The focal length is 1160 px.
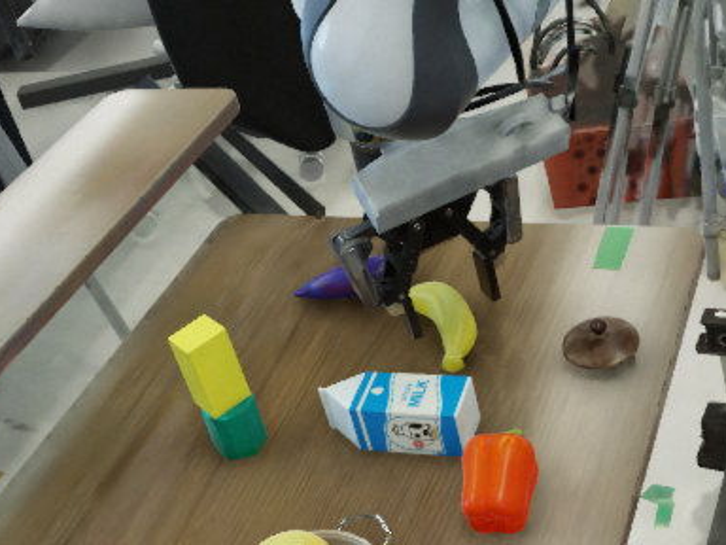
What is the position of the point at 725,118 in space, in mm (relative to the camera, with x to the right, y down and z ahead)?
(556, -237, 1773)

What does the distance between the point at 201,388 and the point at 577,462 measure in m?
0.26

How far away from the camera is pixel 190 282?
1.03m

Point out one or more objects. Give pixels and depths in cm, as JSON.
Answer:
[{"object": "teal green block", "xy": [237, 426], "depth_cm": 81.2}, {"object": "milk carton", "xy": [360, 415], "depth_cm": 78.6}, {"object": "brown disc", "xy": [587, 351], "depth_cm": 81.3}, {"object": "yellow block", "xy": [197, 364], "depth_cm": 78.3}, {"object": "bell pepper", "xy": [484, 502], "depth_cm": 69.9}, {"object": "yellow banana", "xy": [454, 343], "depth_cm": 85.1}]

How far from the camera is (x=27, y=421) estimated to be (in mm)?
2082

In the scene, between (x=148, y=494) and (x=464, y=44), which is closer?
(x=464, y=44)

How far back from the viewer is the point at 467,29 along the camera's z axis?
23.30 inches

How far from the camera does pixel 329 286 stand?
94.5 cm

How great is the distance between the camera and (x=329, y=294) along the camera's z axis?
0.95m

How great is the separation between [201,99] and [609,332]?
0.42 meters

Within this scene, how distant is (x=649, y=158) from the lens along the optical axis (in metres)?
1.71

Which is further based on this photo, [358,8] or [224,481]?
[224,481]

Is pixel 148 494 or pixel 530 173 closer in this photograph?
pixel 148 494

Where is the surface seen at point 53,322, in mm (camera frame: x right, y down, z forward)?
(-610, 99, 2323)

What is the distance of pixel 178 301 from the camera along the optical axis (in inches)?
39.88

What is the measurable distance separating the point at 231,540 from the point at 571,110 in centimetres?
35.5

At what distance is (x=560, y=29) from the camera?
7.655ft

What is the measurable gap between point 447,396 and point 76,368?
60.07 inches
